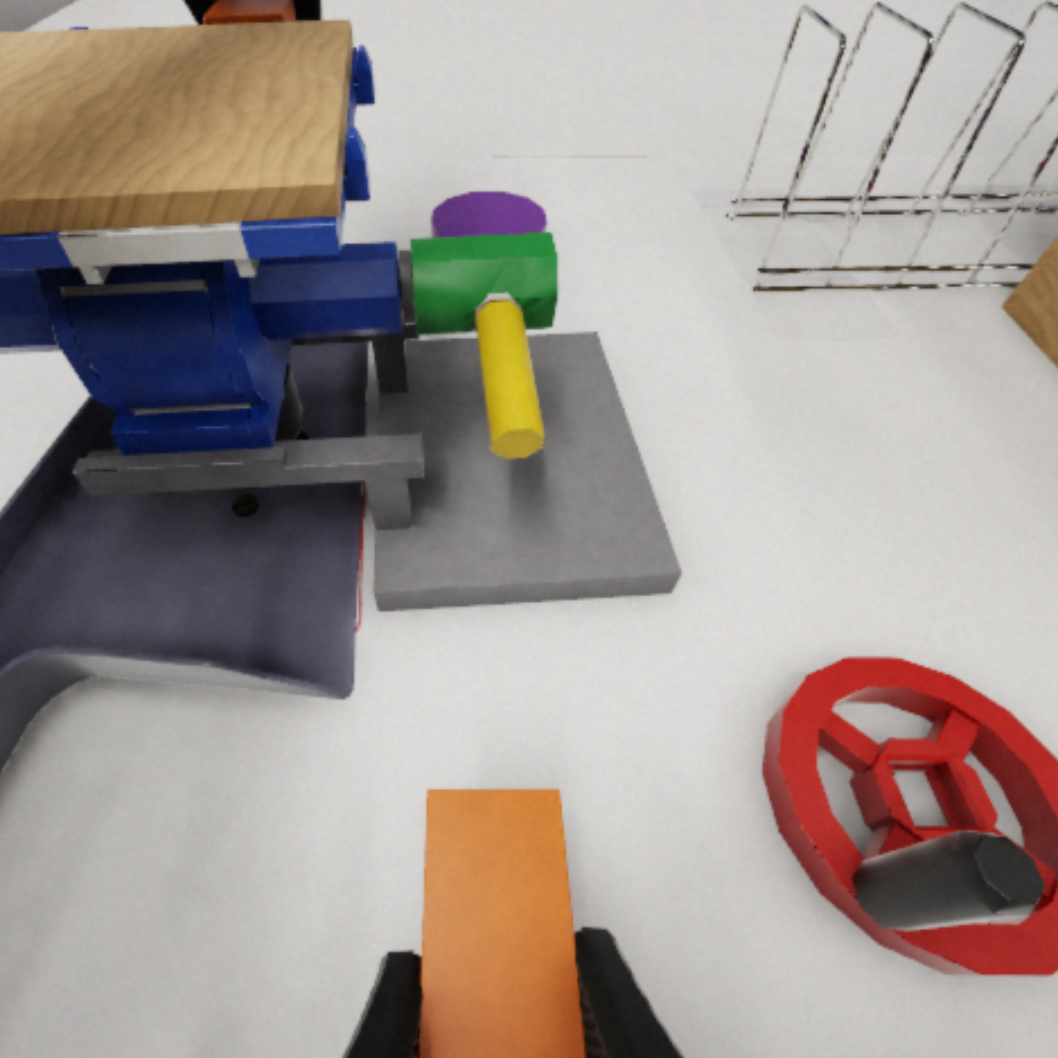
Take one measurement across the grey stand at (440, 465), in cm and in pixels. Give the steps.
Real size ≈ 18.4 cm
Opposite edges: (86, 487), (640, 453)
Size in the image = sqrt((640 - 86)^2 + (487 - 453)^2) = 555 px
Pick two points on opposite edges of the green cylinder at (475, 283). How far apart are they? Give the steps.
Real size ≈ 4.1 cm
Opposite edges: (412, 287), (557, 279)
Size in the image = sqrt((557 - 412)^2 + (287 - 279)^2) = 145 px
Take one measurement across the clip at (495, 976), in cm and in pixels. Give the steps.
Real size ≈ 2.4 cm
Opposite edges: (422, 976), (576, 976)
Size in the image = 576 - 422 = 154 px
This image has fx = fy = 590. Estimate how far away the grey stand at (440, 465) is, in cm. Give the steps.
Distance = focal length * real size / size in the image = 590 * 18.4 / 555 = 19.6 cm
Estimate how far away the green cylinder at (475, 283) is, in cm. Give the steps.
Distance = focal length * real size / size in the image = 590 * 4.1 / 145 = 16.7 cm
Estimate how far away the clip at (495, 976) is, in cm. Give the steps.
Distance = focal length * real size / size in the image = 590 * 2.4 / 154 = 9.2 cm
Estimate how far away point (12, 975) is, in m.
0.137
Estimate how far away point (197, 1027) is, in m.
0.131
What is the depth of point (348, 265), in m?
0.164
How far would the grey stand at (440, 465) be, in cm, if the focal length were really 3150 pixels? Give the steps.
Distance = focal length * real size / size in the image = 3150 * 18.4 / 555 = 104.4 cm
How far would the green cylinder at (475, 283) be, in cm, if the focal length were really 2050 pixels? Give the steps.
Distance = focal length * real size / size in the image = 2050 * 4.1 / 145 = 58.0 cm
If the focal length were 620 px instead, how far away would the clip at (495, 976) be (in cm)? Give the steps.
Distance = focal length * real size / size in the image = 620 * 2.4 / 154 = 9.7 cm
